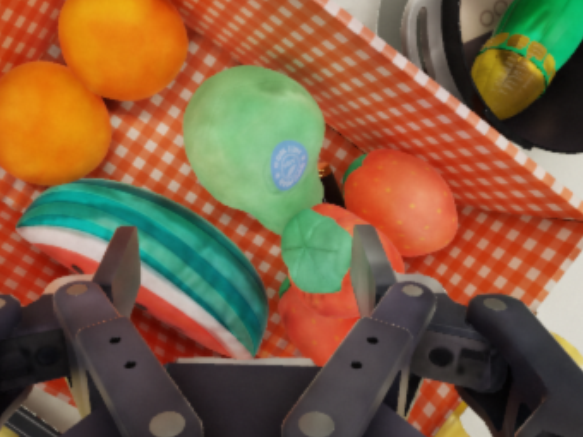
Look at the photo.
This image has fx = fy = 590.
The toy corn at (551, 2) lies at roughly 10.9 inches from the camera.
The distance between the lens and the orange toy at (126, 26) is 9.4 inches.
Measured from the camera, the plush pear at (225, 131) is 9.3 inches away.
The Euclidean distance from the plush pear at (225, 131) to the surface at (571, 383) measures 6.1 inches.
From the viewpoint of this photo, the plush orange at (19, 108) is 9.5 inches away.
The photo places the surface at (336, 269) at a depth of 9.5 inches.
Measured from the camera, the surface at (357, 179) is 11.2 inches away.
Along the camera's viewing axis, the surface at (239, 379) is 4.8 inches out.
